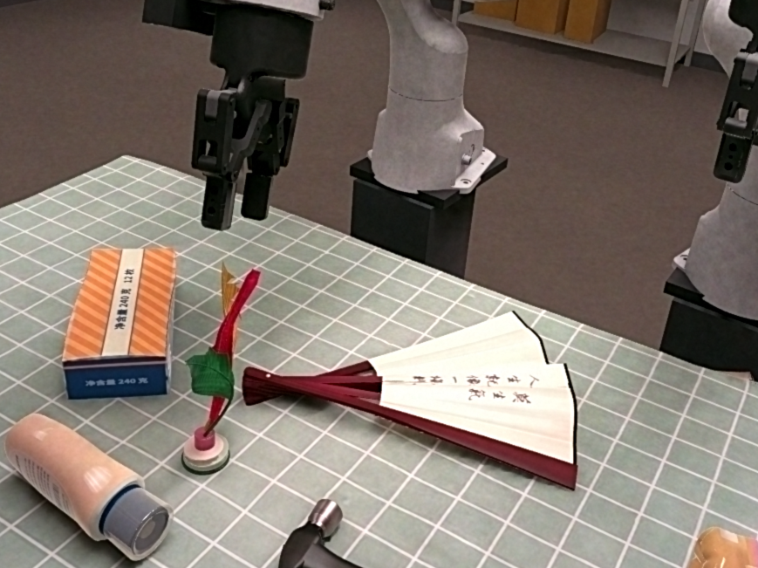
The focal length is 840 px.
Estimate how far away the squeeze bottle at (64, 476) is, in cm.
68.4
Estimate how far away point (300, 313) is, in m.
0.96
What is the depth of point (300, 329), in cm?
93.1
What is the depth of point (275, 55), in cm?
62.2
